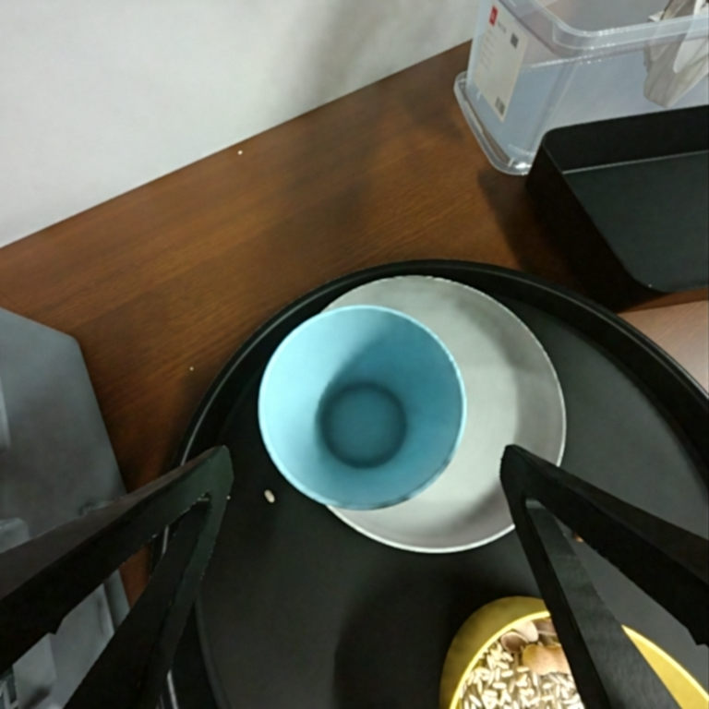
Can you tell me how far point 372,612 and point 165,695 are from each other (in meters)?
0.109

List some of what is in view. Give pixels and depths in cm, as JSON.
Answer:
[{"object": "yellow bowl", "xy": [464, 659], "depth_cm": 12.0}, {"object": "clear lid", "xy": [479, 132], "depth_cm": 31.2}, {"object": "blue cup", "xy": [347, 438], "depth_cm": 17.4}]

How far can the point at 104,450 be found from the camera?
0.649ft

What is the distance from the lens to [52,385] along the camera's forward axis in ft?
0.632

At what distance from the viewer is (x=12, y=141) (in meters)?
0.241

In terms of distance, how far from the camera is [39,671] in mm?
113

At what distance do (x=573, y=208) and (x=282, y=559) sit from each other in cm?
34.1

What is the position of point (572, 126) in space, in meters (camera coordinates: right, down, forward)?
(0.201, -0.211, 0.253)

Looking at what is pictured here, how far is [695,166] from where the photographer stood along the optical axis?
0.285m

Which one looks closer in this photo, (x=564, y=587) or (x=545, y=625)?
(x=564, y=587)

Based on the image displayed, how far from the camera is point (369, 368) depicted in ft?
0.541

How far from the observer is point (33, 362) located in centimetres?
19.1

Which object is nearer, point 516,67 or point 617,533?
point 617,533

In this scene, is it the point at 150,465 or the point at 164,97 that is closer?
the point at 150,465

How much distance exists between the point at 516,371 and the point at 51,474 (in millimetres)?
305

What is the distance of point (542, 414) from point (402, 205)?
0.234 metres

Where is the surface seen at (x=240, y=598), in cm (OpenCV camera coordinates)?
(-6.9, 14.7, 16.6)

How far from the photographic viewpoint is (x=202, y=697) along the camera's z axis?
14.4cm
